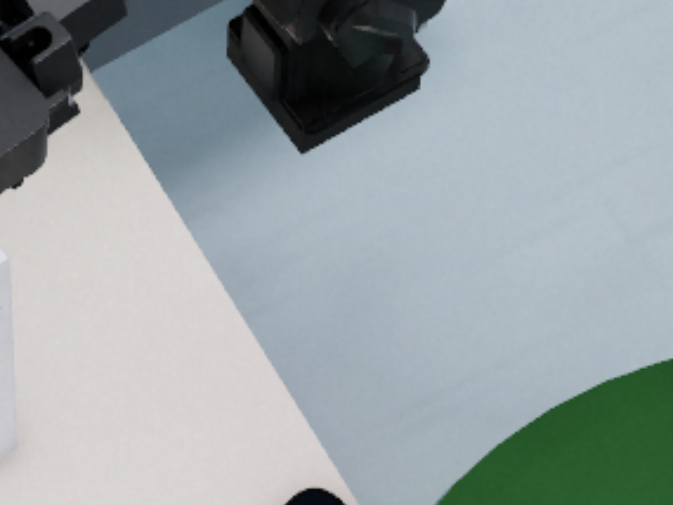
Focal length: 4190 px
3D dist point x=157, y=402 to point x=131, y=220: 0.09 meters
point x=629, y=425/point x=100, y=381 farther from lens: point x=629, y=425
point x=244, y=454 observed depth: 1.71 meters
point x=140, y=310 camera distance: 1.74 meters
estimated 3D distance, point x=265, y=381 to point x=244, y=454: 0.03 meters
